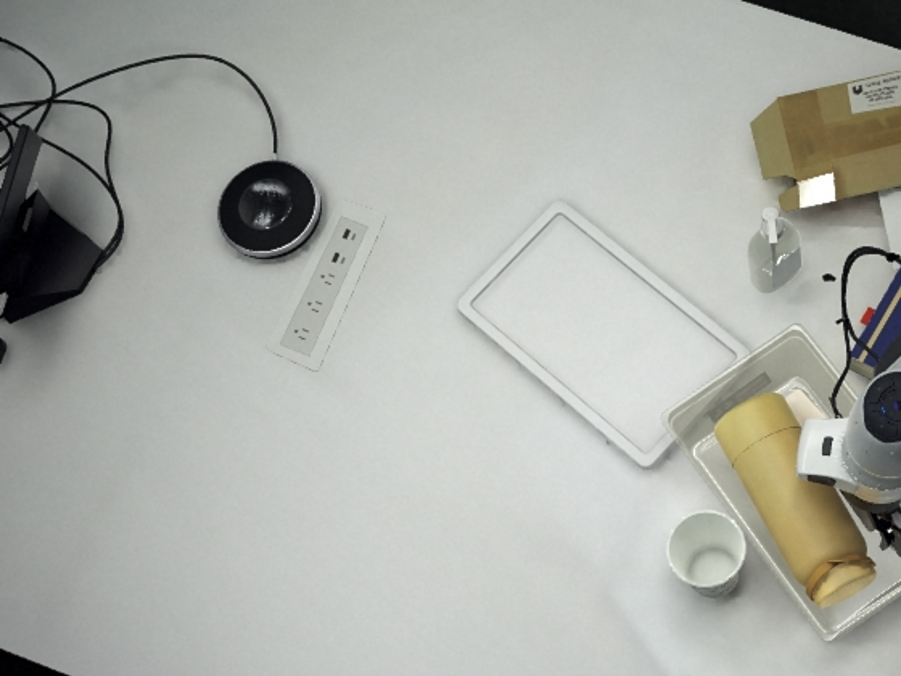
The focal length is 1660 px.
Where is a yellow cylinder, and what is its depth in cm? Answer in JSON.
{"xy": [813, 531], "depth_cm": 183.1}
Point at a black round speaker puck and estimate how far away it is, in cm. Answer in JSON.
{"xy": [256, 203], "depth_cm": 212.0}
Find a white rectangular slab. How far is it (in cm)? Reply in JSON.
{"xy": [613, 330], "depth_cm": 202.5}
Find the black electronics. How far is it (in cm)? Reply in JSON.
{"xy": [44, 239], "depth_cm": 214.4}
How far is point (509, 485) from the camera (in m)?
1.992
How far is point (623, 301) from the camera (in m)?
2.035
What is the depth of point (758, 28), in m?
2.141
